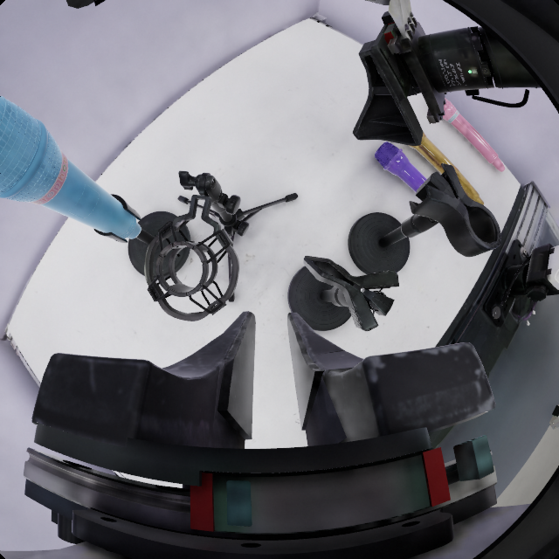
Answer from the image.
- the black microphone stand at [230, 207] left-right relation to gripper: left
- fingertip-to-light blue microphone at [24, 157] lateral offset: 4.4 in left
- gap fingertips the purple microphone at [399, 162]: 15.6 in
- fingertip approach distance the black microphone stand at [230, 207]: 6.2 in
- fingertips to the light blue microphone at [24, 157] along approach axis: 0.5 in
